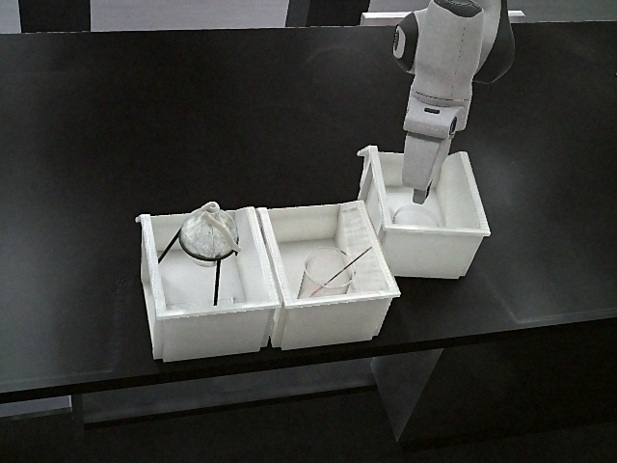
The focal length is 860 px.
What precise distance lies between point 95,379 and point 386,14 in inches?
45.74

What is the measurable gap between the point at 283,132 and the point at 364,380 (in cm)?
82.1

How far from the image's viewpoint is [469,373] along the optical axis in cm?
176.8

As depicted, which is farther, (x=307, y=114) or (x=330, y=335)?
(x=307, y=114)

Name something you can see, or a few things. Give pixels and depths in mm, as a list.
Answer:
- clear glass vessel (202,232): 1107 mm
- black tripod stand (219,265): 1133 mm

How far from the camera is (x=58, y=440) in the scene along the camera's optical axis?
1536 mm

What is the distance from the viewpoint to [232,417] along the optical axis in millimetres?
1979

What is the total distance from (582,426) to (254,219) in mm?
1280

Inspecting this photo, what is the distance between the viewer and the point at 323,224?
1326mm

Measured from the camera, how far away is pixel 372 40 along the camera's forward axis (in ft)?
5.712

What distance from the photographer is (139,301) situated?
121.6 centimetres

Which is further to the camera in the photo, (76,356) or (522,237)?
(522,237)

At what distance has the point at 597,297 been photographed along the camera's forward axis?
136.5 cm

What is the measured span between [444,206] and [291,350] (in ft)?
1.263

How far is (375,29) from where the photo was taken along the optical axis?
1.768 m

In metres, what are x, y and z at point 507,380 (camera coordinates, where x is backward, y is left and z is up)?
(-1.833, -0.419, -0.314)

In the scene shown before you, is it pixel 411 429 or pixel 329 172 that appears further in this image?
pixel 411 429

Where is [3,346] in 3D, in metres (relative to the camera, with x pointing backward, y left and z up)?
(-1.131, 0.403, -0.152)
